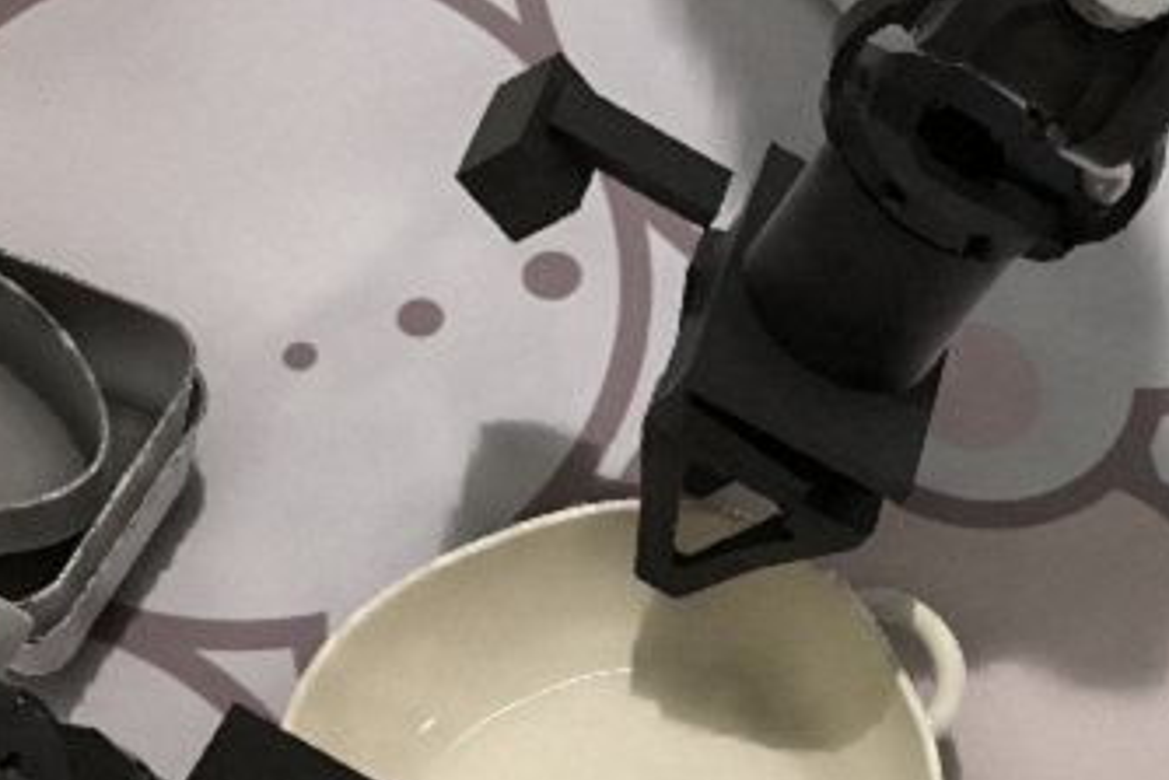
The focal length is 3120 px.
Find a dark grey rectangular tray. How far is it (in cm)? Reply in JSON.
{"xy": [148, 515], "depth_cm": 88.4}
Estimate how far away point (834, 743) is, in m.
0.884
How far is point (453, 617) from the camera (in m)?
0.875
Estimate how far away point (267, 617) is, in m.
0.902
